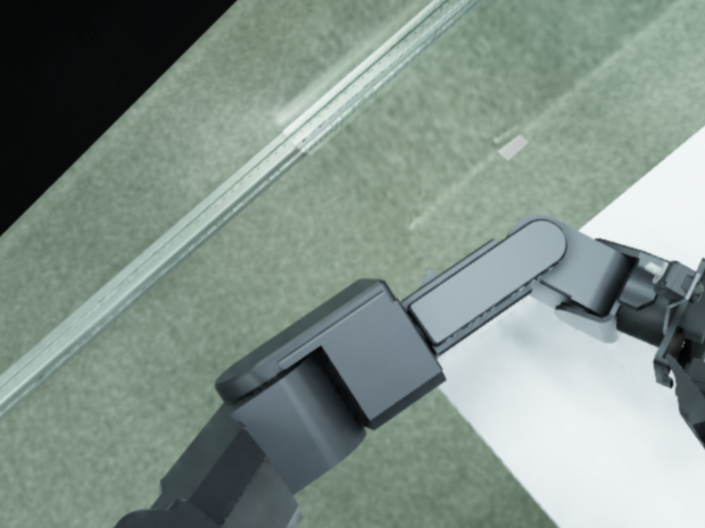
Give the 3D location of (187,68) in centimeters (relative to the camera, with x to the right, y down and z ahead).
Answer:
(-26.6, -31.5, 241.1)

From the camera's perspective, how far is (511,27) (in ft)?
7.61

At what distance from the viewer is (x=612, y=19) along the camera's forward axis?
228.9 centimetres

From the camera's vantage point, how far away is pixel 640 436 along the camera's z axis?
4.509 feet

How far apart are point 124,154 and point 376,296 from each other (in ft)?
3.91

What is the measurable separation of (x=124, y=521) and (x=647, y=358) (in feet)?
2.06

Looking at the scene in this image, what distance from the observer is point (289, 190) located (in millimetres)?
2292

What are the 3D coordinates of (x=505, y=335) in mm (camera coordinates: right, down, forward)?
(143, 67, 1434)

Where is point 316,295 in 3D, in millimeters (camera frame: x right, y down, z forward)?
(-53, 46, 2218)

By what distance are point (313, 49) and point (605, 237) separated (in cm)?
102.3

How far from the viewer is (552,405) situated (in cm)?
140.1

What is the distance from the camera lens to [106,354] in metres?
2.25

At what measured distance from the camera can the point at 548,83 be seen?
2271mm

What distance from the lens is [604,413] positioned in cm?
138.8

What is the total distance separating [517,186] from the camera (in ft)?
7.28

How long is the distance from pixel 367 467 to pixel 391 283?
272mm

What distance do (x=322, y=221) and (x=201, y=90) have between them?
317 millimetres
